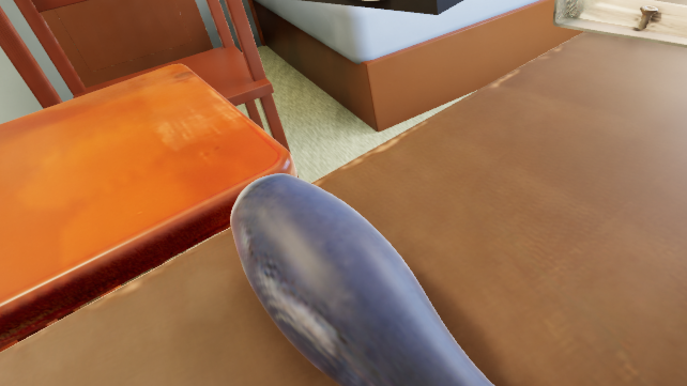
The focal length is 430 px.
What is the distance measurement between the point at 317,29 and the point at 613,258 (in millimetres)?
1909

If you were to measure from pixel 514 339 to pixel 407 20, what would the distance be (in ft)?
5.450

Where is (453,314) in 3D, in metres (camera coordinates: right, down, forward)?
(0.024, 0.026, 0.094)

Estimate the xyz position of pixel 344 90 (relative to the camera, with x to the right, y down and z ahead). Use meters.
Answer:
(0.016, -0.459, 1.931)

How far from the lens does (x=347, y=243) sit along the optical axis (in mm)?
80

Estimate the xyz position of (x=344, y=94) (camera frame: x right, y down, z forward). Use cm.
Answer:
(1.6, -44.6, 195.6)

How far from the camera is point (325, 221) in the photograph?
84 mm

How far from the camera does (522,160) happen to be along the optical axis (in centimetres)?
12.9

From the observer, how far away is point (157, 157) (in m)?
0.363

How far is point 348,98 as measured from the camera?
1927mm

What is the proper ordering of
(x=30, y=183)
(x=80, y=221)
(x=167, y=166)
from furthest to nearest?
(x=30, y=183)
(x=167, y=166)
(x=80, y=221)

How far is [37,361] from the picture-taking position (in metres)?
0.109

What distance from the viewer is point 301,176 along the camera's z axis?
5.369 ft

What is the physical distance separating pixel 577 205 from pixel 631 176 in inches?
0.80

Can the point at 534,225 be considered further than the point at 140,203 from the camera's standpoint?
No

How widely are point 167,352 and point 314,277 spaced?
0.048m

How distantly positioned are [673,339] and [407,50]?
1.669 m

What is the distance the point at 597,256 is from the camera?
0.097 metres

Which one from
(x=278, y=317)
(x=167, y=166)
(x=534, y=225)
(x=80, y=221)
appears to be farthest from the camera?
(x=167, y=166)

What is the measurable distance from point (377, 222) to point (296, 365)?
0.044 m

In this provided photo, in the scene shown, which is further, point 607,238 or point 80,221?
point 80,221

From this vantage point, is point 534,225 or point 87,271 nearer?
point 534,225

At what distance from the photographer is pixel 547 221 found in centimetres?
10.8
